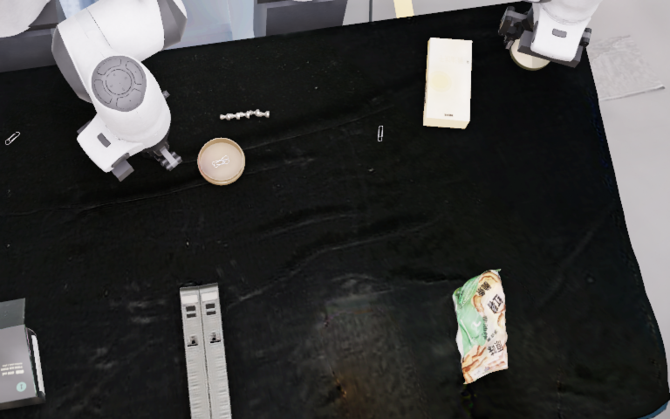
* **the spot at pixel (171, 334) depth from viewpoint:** 1.6 m.
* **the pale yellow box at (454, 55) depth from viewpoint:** 1.8 m.
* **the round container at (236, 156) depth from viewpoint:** 1.7 m.
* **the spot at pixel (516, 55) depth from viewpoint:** 1.7 m.
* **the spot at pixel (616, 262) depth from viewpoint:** 1.7 m.
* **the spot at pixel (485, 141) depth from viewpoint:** 1.8 m.
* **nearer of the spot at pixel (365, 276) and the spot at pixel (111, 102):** The spot at pixel (111, 102).
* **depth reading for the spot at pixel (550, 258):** 1.7 m.
